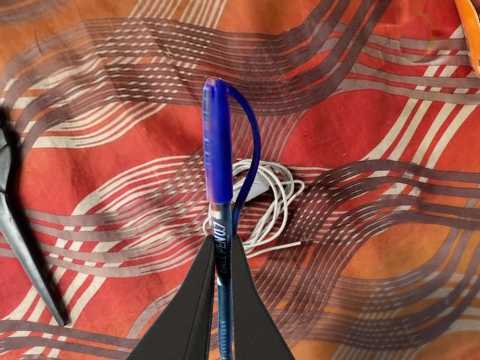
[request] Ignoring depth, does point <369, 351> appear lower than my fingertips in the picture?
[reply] Yes.
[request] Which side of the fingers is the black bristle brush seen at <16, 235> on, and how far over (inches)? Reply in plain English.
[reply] The horizontal offset in the image from the tool tip to the black bristle brush seen at <16, 235> is 6.5 inches to the left.
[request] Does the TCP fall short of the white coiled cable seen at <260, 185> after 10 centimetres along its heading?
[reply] No.
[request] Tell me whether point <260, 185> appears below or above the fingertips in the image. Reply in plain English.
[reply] Point <260, 185> appears above the fingertips in the image.
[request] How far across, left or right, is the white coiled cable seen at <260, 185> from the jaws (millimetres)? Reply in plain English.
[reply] Compared with the fingertips, the white coiled cable seen at <260, 185> sits off to the side by 22 millimetres to the right.
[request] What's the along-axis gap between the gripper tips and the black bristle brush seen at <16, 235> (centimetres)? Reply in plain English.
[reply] Looking down the gripper's axis, the fingertips are behind the black bristle brush seen at <16, 235> by 5.9 centimetres.
